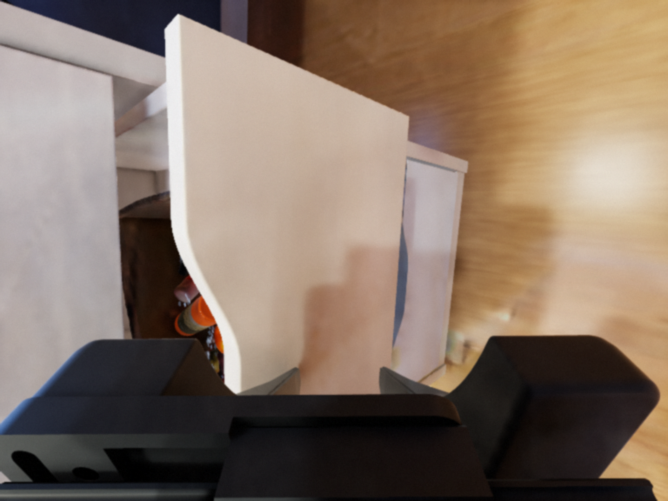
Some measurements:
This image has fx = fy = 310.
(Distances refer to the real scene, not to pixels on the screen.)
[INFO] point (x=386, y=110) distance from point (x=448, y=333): 46 cm
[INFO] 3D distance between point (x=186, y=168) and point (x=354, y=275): 11 cm
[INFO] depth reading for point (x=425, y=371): 48 cm
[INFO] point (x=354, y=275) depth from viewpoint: 18 cm
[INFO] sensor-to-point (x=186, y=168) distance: 11 cm
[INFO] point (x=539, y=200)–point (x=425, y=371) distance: 30 cm
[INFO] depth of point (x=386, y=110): 18 cm
